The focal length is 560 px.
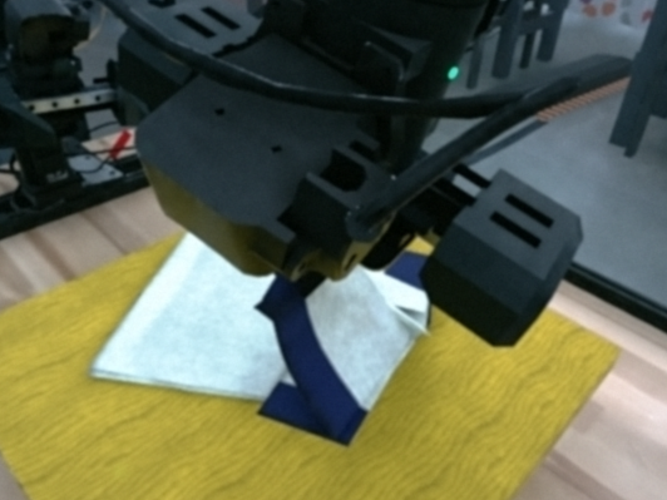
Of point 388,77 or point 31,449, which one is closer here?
point 388,77

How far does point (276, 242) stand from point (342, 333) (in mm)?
174

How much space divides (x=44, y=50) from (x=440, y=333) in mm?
430

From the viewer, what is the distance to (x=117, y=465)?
13.42 inches

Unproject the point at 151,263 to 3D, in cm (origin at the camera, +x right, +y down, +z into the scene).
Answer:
(-15.8, 1.2, 49.6)

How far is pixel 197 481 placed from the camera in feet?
1.095

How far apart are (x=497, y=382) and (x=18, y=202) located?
65.0 cm

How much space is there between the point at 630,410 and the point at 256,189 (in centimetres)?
50.0

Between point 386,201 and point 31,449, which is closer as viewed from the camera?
point 386,201

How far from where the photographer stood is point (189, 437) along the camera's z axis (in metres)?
0.357

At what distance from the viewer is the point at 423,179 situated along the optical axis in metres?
0.123

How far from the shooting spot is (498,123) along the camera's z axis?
0.392 feet

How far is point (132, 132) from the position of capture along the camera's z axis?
94.6 cm

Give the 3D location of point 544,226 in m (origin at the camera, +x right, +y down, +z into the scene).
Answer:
(0.072, -0.008, 0.190)

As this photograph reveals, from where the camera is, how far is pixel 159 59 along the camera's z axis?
0.688ft

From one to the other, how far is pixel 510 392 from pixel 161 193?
0.312 metres

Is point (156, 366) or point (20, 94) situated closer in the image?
point (156, 366)

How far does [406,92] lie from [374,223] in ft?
0.202

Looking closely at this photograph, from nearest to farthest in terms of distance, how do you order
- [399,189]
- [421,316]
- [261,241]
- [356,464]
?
[399,189]
[261,241]
[356,464]
[421,316]

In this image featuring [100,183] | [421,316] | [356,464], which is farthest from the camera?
[100,183]

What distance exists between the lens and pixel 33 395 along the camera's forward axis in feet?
1.247

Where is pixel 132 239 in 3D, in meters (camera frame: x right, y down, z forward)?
(-0.247, -0.013, 0.703)

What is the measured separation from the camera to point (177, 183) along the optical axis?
143 millimetres
